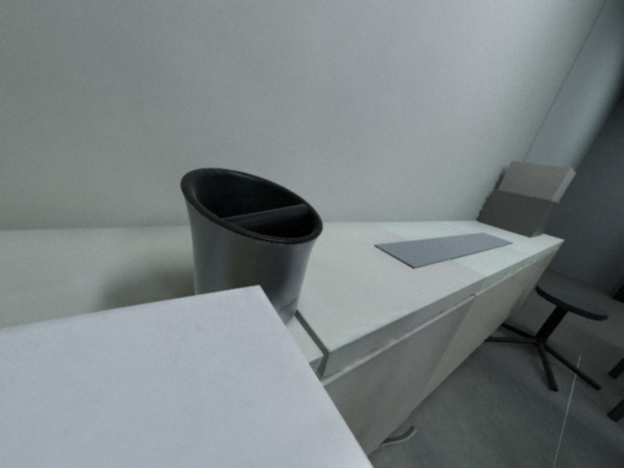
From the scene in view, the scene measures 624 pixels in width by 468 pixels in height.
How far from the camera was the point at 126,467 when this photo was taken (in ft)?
0.201

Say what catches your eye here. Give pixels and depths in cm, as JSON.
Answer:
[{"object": "container", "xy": [262, 200], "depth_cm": 33.6}]

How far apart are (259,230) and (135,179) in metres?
0.392

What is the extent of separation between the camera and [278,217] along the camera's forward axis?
255mm

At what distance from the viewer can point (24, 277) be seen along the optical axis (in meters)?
0.281

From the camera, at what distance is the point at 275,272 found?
0.229 meters

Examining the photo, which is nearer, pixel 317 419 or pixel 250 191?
pixel 317 419

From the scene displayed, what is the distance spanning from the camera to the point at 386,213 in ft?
3.183

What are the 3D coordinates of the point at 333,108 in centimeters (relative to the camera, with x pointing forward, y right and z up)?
(62.1, 6.4, 37.0)

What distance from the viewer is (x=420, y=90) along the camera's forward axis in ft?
2.573

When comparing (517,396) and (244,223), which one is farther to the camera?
(517,396)

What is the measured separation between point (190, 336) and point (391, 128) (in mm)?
880

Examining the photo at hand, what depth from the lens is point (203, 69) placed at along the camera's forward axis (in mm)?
430

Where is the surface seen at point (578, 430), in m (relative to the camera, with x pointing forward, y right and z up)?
(0.993, 1.259, -0.926)

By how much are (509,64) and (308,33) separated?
46.29 inches

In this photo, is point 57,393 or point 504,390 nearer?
point 57,393

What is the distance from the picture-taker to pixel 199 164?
492 millimetres

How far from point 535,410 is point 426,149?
4.563 feet
